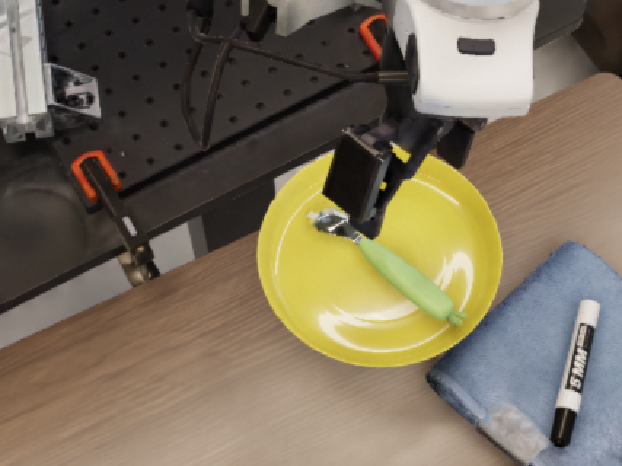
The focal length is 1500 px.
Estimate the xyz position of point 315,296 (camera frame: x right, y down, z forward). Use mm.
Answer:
(3, 48, 1130)

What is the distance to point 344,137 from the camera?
901 millimetres

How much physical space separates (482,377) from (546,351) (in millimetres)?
55

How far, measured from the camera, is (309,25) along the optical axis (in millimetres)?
1269

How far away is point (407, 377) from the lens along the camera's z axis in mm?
1180

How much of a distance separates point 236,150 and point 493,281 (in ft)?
0.813

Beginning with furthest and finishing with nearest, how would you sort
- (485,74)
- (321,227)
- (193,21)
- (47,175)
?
1. (47,175)
2. (321,227)
3. (193,21)
4. (485,74)

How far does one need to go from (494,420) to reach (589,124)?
0.287 m

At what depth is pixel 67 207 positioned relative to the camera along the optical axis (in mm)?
1213

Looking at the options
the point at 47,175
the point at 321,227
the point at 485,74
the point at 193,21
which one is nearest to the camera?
the point at 485,74

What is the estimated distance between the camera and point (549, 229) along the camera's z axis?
1.234 metres

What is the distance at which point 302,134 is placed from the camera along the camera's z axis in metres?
1.238

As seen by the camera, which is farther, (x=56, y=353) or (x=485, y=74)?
(x=56, y=353)

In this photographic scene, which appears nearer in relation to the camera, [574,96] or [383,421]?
[383,421]

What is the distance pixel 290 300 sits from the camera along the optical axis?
3.707 ft

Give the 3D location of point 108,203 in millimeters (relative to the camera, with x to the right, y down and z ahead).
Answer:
(-159, -23, 1180)

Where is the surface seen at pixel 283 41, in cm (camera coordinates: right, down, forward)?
(-2.3, -16.1, 126.3)

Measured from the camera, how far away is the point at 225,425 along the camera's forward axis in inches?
45.83

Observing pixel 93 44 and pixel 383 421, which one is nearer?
pixel 383 421

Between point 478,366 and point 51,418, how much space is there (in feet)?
1.092

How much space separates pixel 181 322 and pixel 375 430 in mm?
178

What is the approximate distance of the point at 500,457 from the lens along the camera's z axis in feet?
3.775

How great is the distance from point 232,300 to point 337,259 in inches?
4.43
